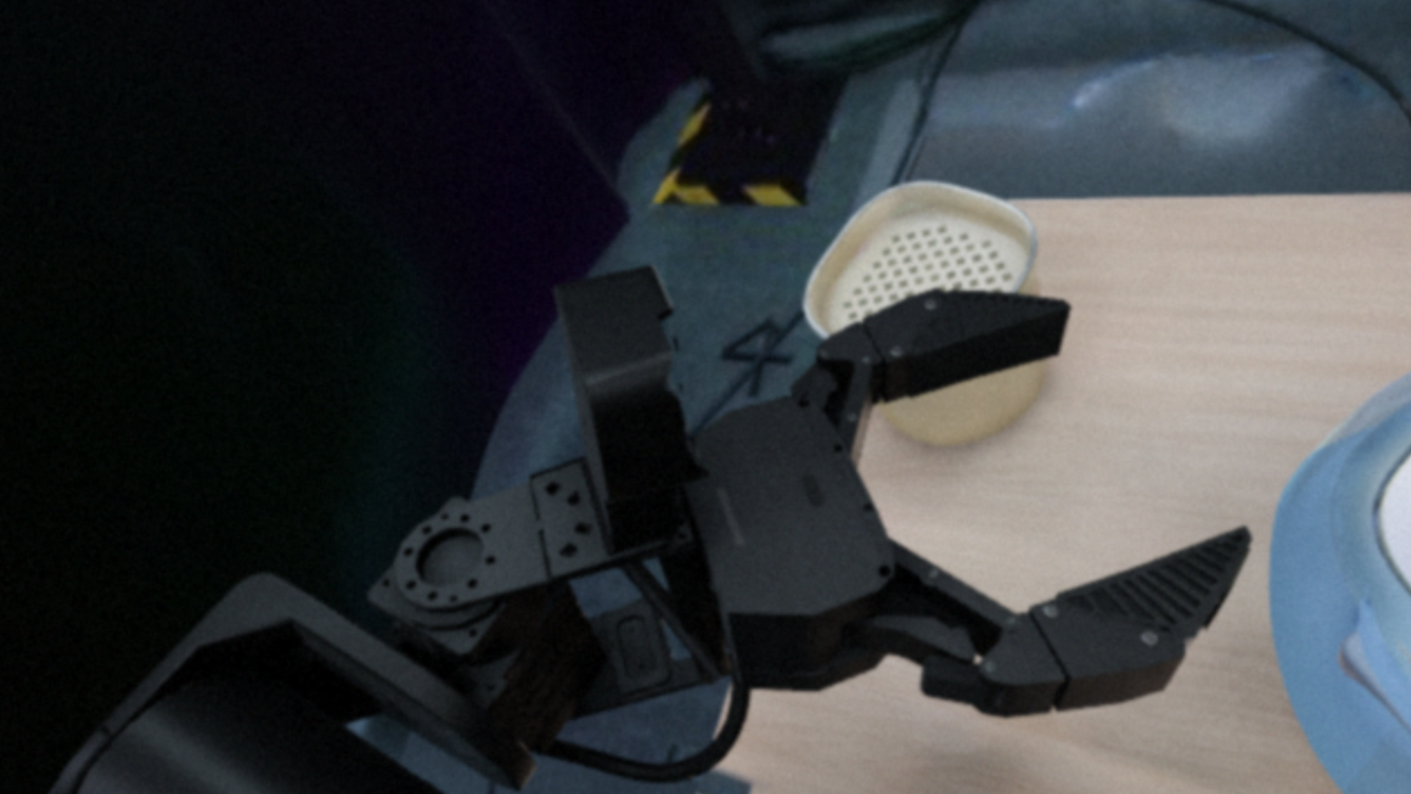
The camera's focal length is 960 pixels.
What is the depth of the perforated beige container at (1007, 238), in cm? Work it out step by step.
Physical size ≈ 15.2 cm
Opposite edges: (811, 272), (1030, 221)
Size in the image = √((1030 − 811)² + (272 − 221)²) = 225 px
Depth = focal length × physical size / size in the image = 960 × 15.2 / 225 = 64.9 cm
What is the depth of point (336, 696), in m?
0.36
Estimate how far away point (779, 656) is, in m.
0.30
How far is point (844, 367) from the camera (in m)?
0.36
